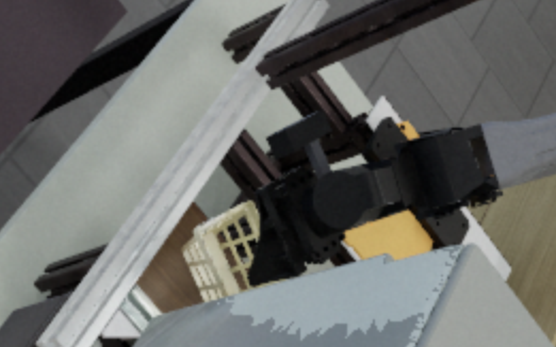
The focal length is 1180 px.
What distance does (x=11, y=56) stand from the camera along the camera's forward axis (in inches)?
58.18

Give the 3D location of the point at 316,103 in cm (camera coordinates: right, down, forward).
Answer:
(5.0, -9.4, 161.7)

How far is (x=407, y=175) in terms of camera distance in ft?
3.93

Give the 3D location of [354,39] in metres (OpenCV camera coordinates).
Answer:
(0.091, -0.162, 1.460)

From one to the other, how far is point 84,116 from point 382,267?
1524 millimetres

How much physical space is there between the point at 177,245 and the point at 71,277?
0.14m

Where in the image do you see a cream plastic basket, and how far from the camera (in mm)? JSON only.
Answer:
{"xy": [199, 258], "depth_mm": 1437}

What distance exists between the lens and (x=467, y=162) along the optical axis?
46.30 inches

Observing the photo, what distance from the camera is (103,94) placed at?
2.54m

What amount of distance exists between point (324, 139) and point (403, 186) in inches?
18.94

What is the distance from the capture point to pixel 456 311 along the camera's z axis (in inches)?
38.18

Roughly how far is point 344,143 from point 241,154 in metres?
0.21

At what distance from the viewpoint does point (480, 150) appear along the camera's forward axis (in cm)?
119.8

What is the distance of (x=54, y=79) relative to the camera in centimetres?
151.7

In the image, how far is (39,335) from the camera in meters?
1.25
